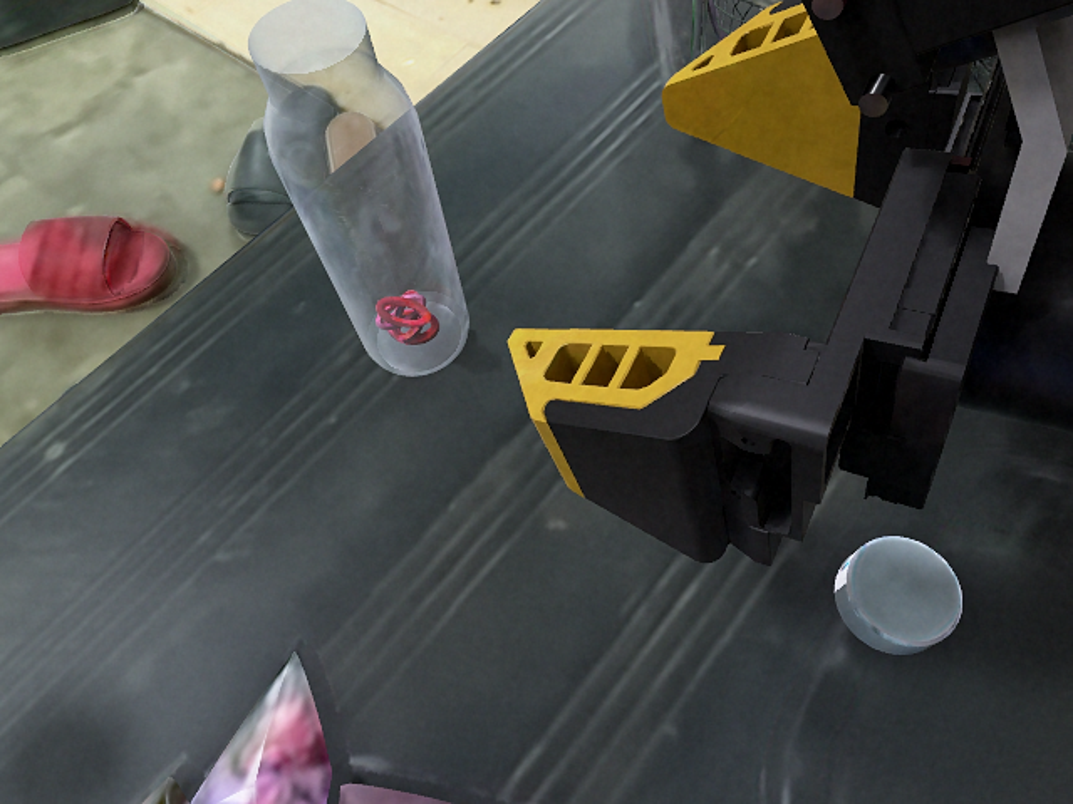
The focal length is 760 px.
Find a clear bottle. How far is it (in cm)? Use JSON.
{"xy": [349, 144], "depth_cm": 20.6}
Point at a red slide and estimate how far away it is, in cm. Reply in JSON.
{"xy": [36, 265], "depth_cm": 82.9}
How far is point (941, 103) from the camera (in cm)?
19.3
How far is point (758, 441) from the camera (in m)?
0.130
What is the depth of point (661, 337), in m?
0.154
